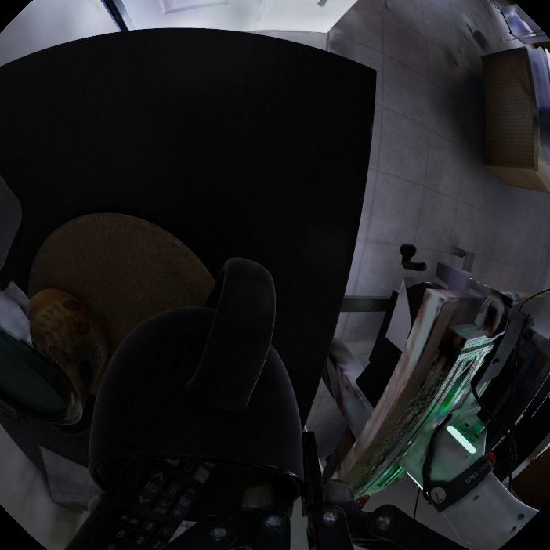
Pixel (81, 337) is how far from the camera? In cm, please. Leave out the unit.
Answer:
12.9
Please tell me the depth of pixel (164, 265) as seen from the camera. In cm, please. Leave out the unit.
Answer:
15.5
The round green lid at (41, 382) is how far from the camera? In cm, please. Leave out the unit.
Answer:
9.2
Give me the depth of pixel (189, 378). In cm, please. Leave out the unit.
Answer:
7.5
